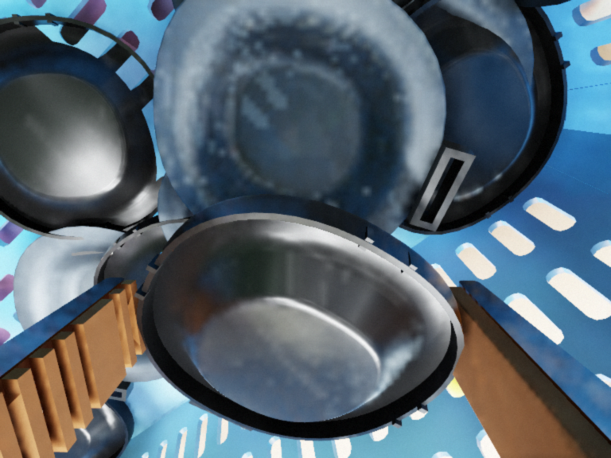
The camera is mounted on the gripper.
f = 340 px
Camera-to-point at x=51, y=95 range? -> 9.0 cm
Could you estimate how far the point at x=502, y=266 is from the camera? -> 9.1 cm
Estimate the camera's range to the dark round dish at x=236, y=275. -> 5.6 cm
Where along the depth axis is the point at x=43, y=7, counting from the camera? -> 8.9 cm
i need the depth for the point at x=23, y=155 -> 9.3 cm
